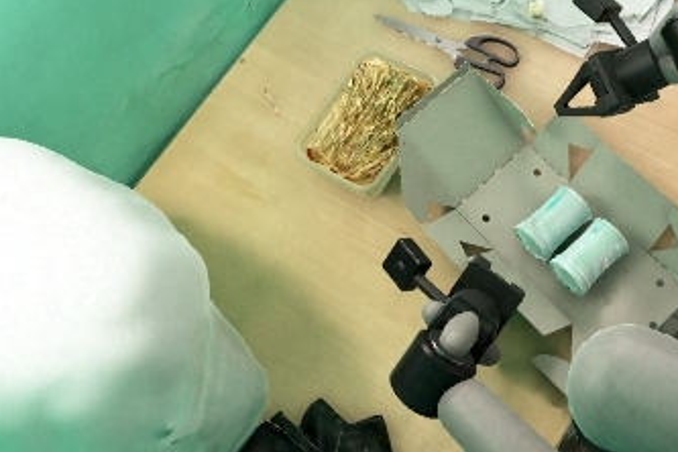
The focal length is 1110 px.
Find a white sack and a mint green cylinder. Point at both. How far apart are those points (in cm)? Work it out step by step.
White sack: pixel (135, 393), depth ≈ 93.7 cm
Mint green cylinder: pixel (601, 251), depth ≈ 125.2 cm
Gap in the image plane ≈ 46.3 cm
Depth gap = 125.2 - 93.7 = 31.5 cm
Distance = √(gap in the image plane² + depth gap²) = √(46.3² + 31.5²) = 56.0 cm
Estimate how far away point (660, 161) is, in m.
1.349
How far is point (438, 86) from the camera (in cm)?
133.4
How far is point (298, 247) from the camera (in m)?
1.361
